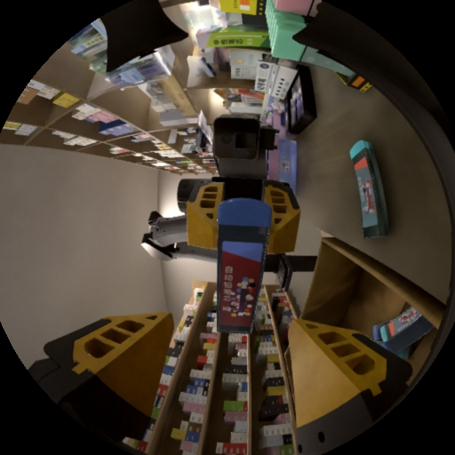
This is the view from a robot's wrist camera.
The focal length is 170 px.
If the end effector wanted to touch the dark pen tray at [304, 85], how should it shift along each of its own axes in centimetres? Round it.
Should be 15 cm to the right, 30 cm up and 26 cm forward.
How far does the hand need to go straight ahead to be even with the teal pack at [385, 209] in centimetres? Round it.
6 cm.
How far vertically does the spot at pixel [325, 160] sit from the gripper's forward line, in the gripper's own frame in centimetres? Round it.
Nudge it 12 cm up.
Along the line the hand is pointing, how far ahead of the fingertips does the blue capped pack at [246, 253] lie in centimetres? Round it.
Something like 3 cm.
Need the left-right offset of the teal pack at [385, 209] wrt the fingertips. Give it in centimetres. Round it.
Estimate: 15 cm to the right.
